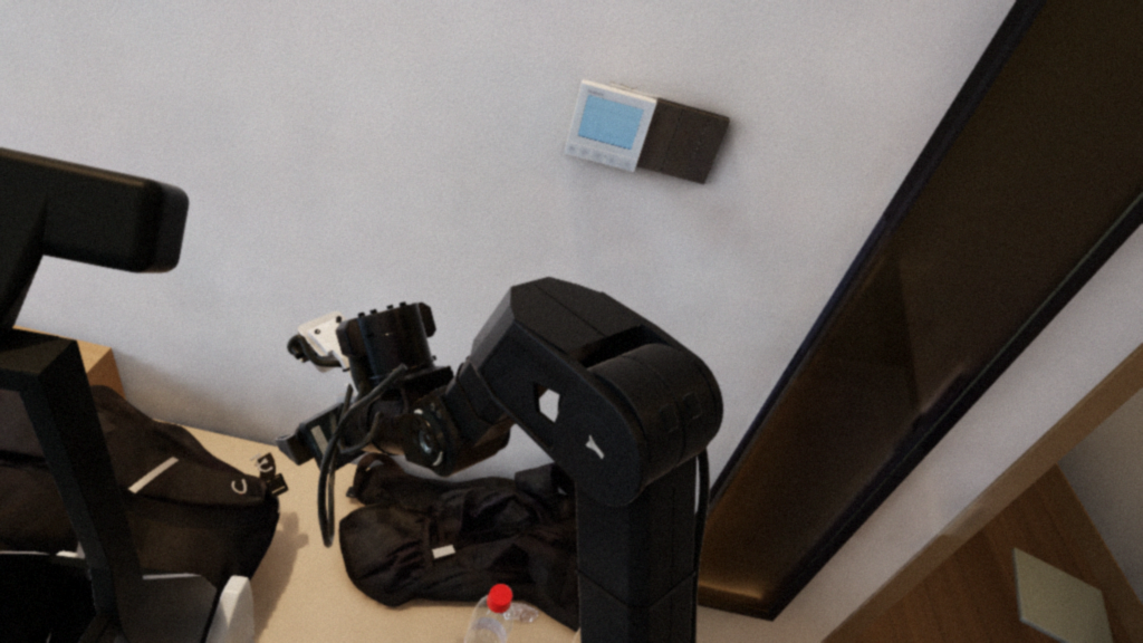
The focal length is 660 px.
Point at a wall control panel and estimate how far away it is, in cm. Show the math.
Location: (599, 125)
Edge pixels: (575, 110), (647, 129)
Span in the image = √((647 - 575)² + (129 - 110)²) = 74 px
Actual span ≈ 8.5 cm
Depth = focal length · actual span / span in the image = 660 · 8.5 / 74 = 75.8 cm
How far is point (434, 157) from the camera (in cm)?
81.6
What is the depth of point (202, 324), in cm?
103.3
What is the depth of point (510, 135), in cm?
78.8
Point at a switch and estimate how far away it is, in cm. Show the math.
Location: (671, 113)
Edge pixels: (648, 169), (670, 103)
Span in the image = √((670 - 648)² + (169 - 103)²) = 70 px
Actual span ≈ 8.1 cm
Depth = focal length · actual span / span in the image = 660 · 8.1 / 70 = 76.4 cm
